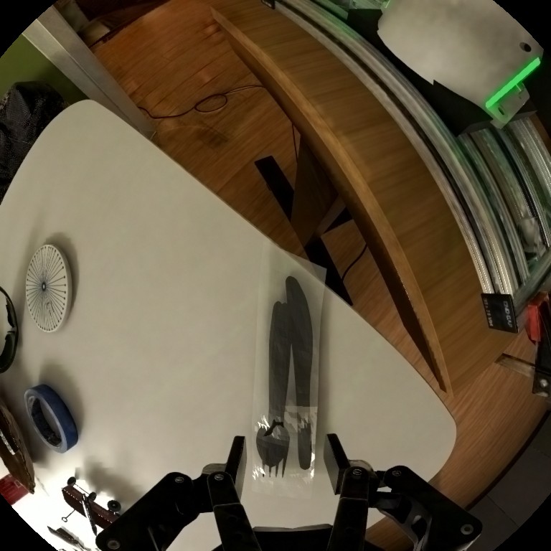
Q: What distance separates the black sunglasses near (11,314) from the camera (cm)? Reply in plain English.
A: The camera sees the black sunglasses near (11,314) at a depth of 19.6 centimetres.
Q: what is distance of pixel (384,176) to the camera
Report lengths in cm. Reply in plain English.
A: Along the camera's viewing axis, pixel (384,176) is 18.1 centimetres out.
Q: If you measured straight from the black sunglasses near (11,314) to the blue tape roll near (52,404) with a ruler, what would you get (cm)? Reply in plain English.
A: Taking depth into account, the black sunglasses near (11,314) and the blue tape roll near (52,404) are 15.3 centimetres apart.
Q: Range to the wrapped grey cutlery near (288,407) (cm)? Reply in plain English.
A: The distance between the lens and the wrapped grey cutlery near (288,407) is 16.6 centimetres.
